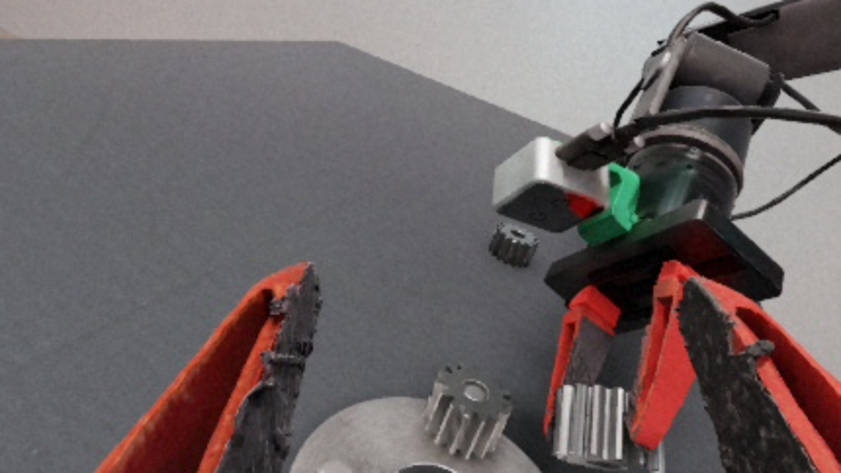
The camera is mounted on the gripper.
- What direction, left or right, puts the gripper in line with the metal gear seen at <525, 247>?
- Aligning the TCP with the metal gear seen at <525, 247> requires a shift to the right.
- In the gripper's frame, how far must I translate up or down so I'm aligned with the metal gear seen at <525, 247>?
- The up/down offset of the metal gear seen at <525, 247> from the tool axis, in the gripper's own frame, is 23 cm down.
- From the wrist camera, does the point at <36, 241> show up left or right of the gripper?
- The lateral correction needed for the point at <36, 241> is to the left.
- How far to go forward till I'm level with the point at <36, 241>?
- The approach depth from the fingertips to the point at <36, 241> is about 20 cm.
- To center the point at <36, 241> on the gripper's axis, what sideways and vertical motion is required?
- The sideways and vertical offset from the gripper's axis to the point at <36, 241> is 27 cm left and 12 cm down.
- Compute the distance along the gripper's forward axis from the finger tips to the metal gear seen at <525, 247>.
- Projected onto the approach axis, the distance from the fingertips to the metal gear seen at <525, 247> comes to 37 cm.
